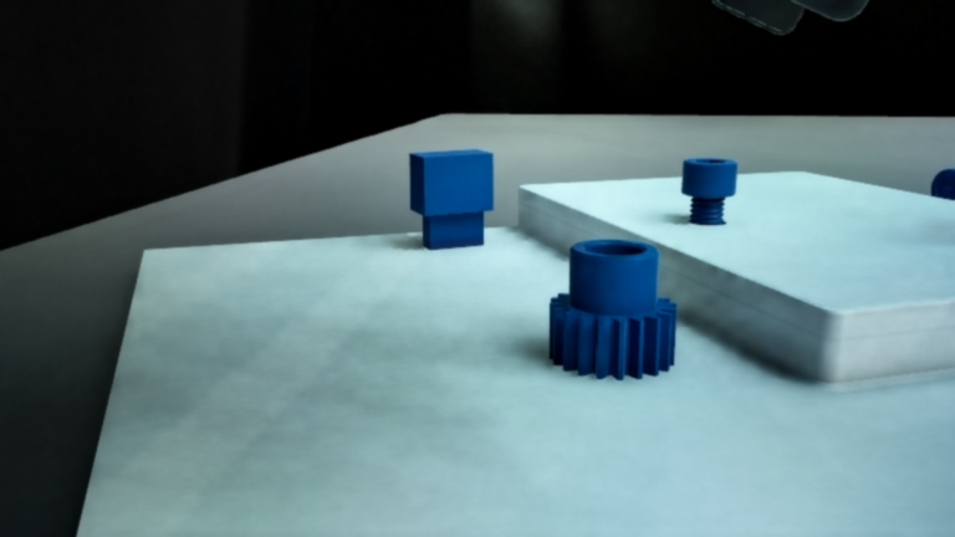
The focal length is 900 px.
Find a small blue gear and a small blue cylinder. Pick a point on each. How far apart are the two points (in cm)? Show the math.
Small blue gear: pixel (607, 337), depth ≈ 15.2 cm
Small blue cylinder: pixel (709, 188), depth ≈ 21.1 cm
Gap in the image plane ≈ 4.5 cm
Depth gap = 21.1 − 15.2 = 5.9 cm
Total distance = √(gap in the image plane² + depth gap²) = √(4.5² + 5.9²) = 7.4 cm
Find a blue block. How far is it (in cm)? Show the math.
Location: (452, 197)
Edge pixels: (451, 150), (453, 248)
Size in the image = √((453 − 451)² + (248 − 150)²) = 98 px
Physical size ≈ 2.8 cm
Depth = focal length × physical size ÷ size in the image = 900 × 2.8 ÷ 98 = 25.7 cm
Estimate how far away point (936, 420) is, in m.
0.135
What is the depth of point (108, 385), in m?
0.168
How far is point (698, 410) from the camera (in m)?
0.139
